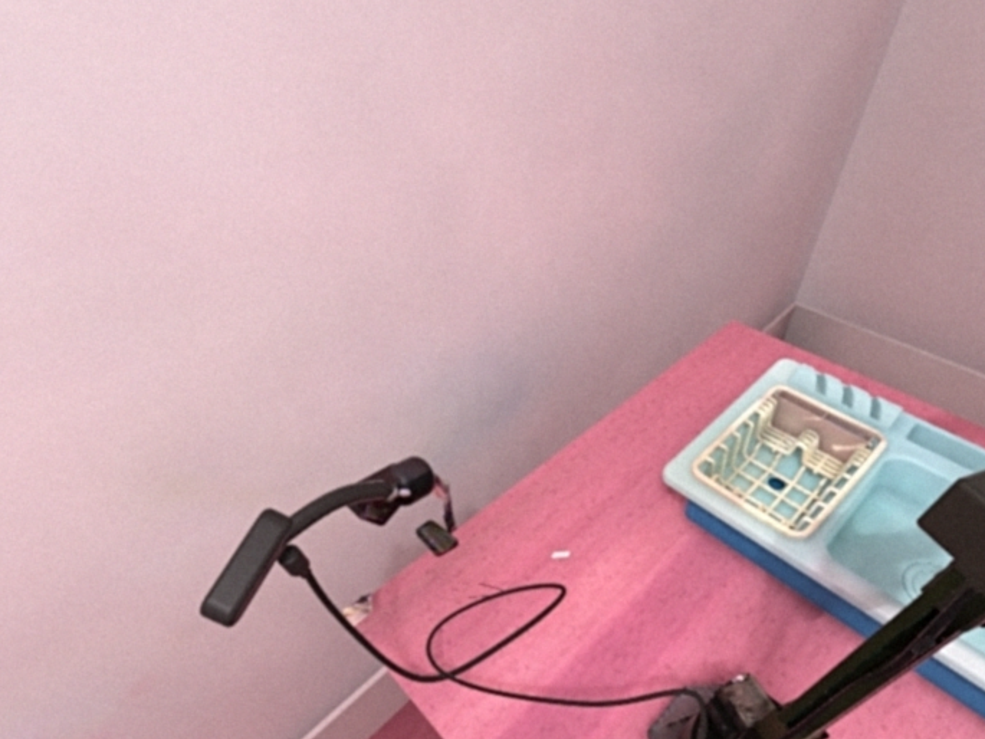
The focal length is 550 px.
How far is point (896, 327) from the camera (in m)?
1.682
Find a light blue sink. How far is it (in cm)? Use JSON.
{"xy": [879, 577], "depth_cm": 60.1}
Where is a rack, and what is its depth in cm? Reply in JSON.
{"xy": [800, 421], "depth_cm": 68.9}
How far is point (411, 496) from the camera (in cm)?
47.9
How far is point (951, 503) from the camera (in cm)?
24.5
